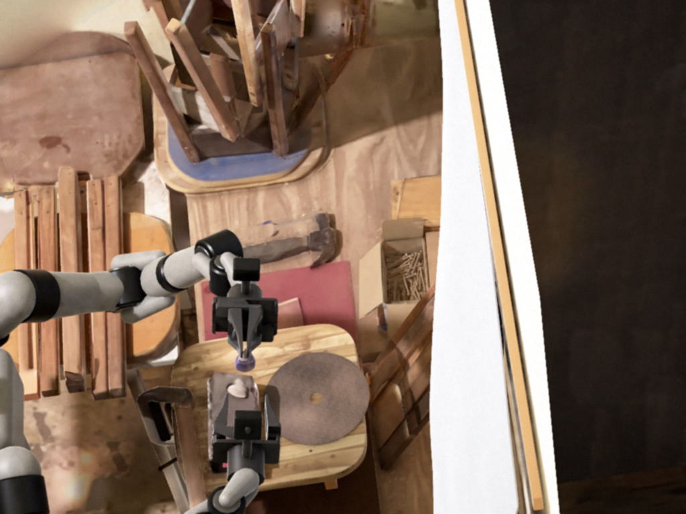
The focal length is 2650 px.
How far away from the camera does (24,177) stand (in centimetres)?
500.3

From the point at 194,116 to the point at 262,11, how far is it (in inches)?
9.18

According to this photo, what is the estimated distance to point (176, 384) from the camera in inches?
175.87

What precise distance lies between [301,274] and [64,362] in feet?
1.523

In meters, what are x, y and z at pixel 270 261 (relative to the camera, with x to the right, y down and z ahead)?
(-0.133, 0.008, 4.873)

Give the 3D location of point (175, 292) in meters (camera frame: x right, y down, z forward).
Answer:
(-0.279, 0.060, 4.413)

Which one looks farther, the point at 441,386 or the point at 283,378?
the point at 283,378

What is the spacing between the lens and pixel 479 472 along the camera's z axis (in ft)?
11.057

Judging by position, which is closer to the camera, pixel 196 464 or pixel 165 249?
pixel 196 464

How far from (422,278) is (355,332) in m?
0.156

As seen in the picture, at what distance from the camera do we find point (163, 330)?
4818 millimetres

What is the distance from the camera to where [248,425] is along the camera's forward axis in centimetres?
396.7

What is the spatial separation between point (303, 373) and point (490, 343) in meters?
1.198

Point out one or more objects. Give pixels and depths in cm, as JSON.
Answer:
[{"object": "tall white sheet", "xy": [464, 426], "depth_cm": 346.7}, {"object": "round brown sanding disc", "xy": [339, 385], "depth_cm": 444.4}]

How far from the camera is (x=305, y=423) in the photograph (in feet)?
14.475

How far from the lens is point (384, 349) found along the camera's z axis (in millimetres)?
4655

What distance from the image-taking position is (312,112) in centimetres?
503.1
